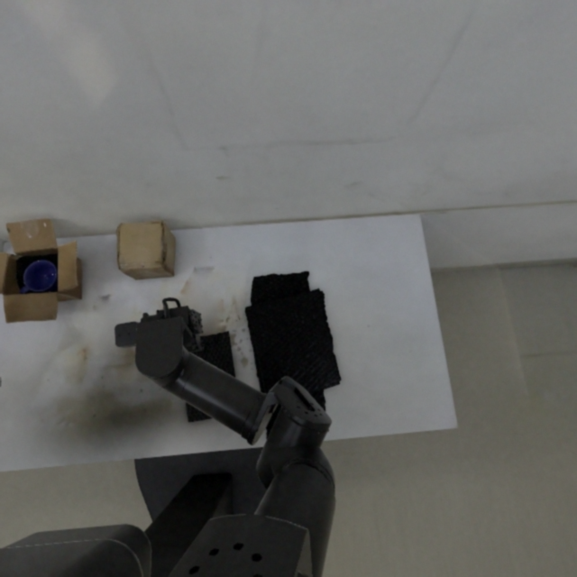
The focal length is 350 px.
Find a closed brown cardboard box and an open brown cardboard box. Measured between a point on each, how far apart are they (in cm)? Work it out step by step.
Closed brown cardboard box: pixel (154, 242), depth ≈ 90.6 cm
Open brown cardboard box: pixel (33, 232), depth ≈ 87.9 cm
Gap across the image ≈ 29.0 cm
Depth gap = 90.6 - 87.9 = 2.7 cm
Total distance = √(gap across the image² + depth gap²) = √(29.0² + 2.7²) = 29.1 cm
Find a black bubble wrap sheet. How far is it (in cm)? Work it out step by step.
Pixel: (303, 354)
Edge pixels: (257, 352), (332, 336)
Size in the image = √((332 - 257)² + (352 - 336)²) = 77 px
True size ≈ 20.6 cm
Depth = focal length × true size / size in the image = 350 × 20.6 / 77 = 93.6 cm
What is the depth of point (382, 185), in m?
0.879
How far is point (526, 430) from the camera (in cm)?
161.0
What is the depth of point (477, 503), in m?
1.533
